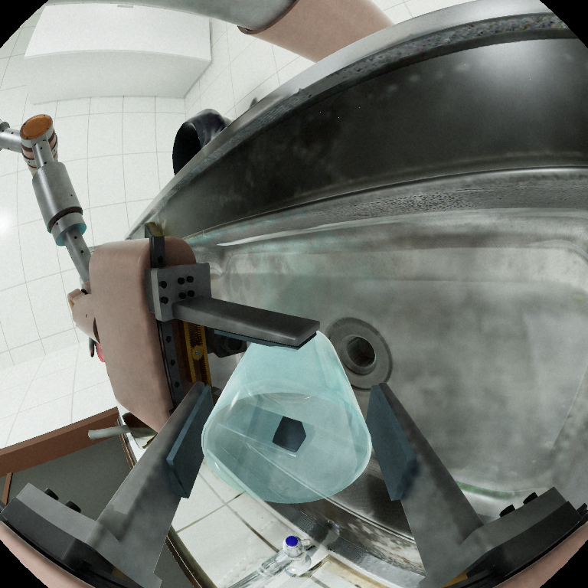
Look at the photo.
1. Is the spot at <404, 409> nearer to the camera than the faucet fitting located at <296, 548>, or the other way round?
spot at <404, 409>
2. Please report the distance between the lens and the spot at <382, 485>. (in centimetres) Round it. Just the number.
25
3. Which object lies further away from the lens, the spot at <376, 404> or the spot at <93, 378>?
spot at <93, 378>
4. Is the spot at <352, 34> more distant from the camera than 50cm?
No
5. What distance separates the spot at <271, 319> from the camera? (in centimetres) Round it. Just the number.
11
6. Not the pixel distance, the real one: how far is the faucet fitting located at <296, 548> from the spot at <404, 409>? (in centimetres) Round it. Just the number.
29
7. I'd like the distance from the camera to the spot at <104, 249>. (in centimetres) Round it. Just the number.
15
